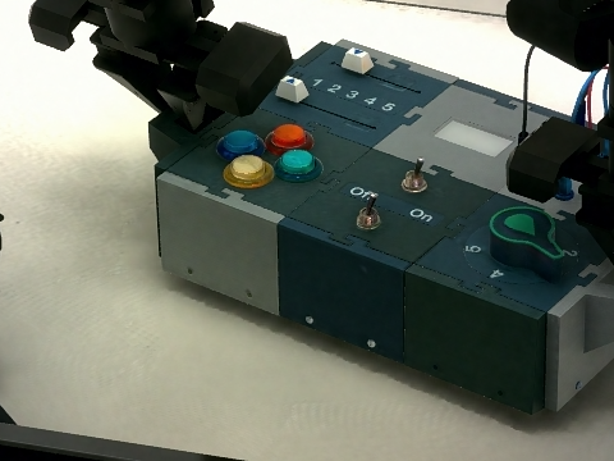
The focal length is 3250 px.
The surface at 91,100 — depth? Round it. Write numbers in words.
Eight feet.

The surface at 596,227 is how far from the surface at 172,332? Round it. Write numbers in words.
One foot.

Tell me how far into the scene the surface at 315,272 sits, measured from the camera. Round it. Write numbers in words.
Seven feet.

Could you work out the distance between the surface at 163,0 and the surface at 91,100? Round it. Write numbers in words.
One foot.

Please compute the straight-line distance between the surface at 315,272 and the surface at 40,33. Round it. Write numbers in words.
One foot.

